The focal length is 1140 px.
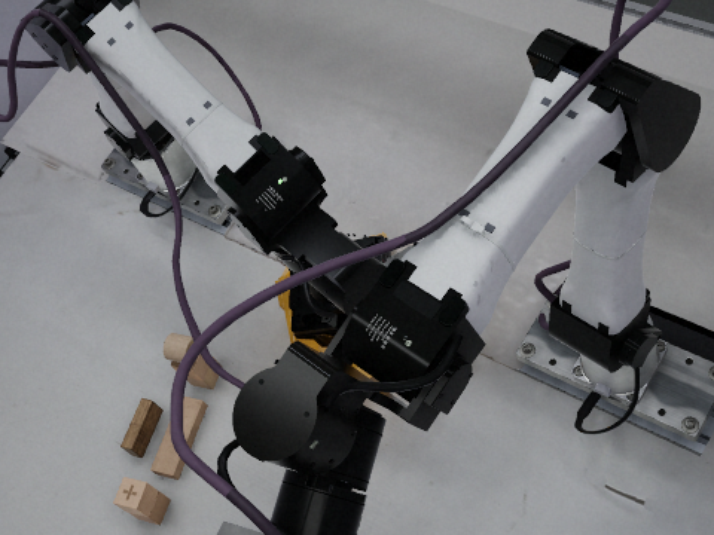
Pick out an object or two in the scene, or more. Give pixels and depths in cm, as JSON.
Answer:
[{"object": "wood cube", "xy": [139, 501], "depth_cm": 118.4}, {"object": "flat dark brown wooden brick", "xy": [150, 410], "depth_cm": 127.5}]

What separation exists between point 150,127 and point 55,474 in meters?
0.410

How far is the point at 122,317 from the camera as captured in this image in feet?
4.524

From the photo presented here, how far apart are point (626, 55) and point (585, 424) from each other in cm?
47.0

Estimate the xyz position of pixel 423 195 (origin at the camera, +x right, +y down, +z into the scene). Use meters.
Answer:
(0.078, -0.085, 1.341)

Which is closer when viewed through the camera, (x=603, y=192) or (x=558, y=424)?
(x=603, y=192)

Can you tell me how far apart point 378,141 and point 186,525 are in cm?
51.0

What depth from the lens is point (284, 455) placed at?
0.665 meters

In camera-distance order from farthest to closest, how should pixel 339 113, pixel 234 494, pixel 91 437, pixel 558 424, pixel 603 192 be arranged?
pixel 339 113 → pixel 91 437 → pixel 558 424 → pixel 603 192 → pixel 234 494

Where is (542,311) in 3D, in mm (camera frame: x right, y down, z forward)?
(195, 46, 1195)

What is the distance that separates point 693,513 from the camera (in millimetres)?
1082

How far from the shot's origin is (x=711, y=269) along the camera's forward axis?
1.195m

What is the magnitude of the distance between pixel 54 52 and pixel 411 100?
50.8 centimetres

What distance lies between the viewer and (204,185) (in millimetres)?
1407

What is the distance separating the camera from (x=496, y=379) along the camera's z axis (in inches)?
47.42

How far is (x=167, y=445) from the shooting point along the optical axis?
4.129 feet

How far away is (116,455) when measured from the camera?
1.289 m

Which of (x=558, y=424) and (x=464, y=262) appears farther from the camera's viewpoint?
(x=558, y=424)
